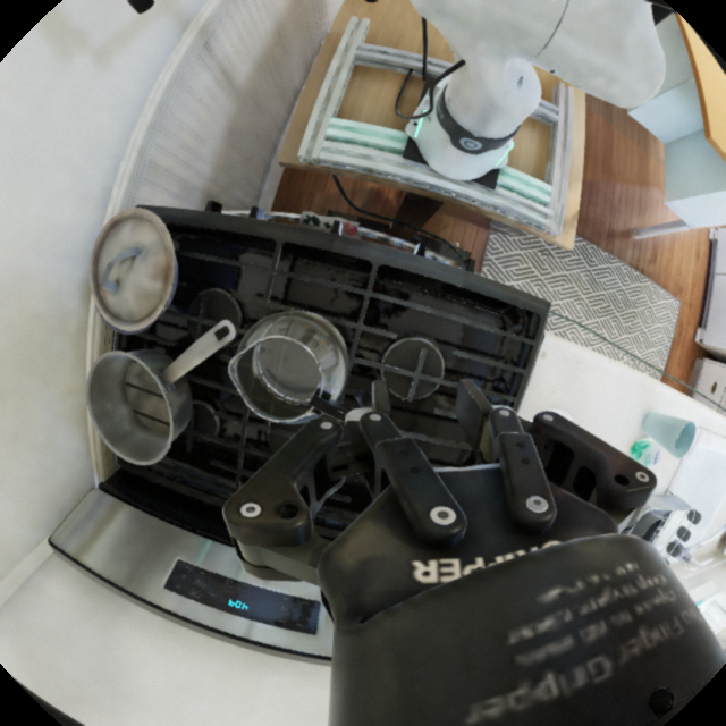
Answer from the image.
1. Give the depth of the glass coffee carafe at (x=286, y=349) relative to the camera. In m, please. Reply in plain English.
From the viewpoint of this photo, the glass coffee carafe at (x=286, y=349) is 0.483m away.
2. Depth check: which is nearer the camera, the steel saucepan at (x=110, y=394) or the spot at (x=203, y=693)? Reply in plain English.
In this photo, of the steel saucepan at (x=110, y=394) and the spot at (x=203, y=693), the one closer to the camera is the spot at (x=203, y=693).
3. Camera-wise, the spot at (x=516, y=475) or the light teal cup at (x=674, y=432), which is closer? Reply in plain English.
In this photo, of the spot at (x=516, y=475) and the light teal cup at (x=674, y=432), the one closer to the camera is the spot at (x=516, y=475).
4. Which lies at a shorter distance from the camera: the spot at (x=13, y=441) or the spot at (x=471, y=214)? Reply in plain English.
Of the spot at (x=13, y=441) and the spot at (x=471, y=214), the shallower in depth is the spot at (x=13, y=441).
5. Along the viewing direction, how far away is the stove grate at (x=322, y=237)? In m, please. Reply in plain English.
The camera is separated from the stove grate at (x=322, y=237) by 0.455m.
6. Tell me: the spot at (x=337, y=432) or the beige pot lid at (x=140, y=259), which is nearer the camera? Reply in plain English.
Of the spot at (x=337, y=432) and the beige pot lid at (x=140, y=259), the camera is closer to the spot at (x=337, y=432).
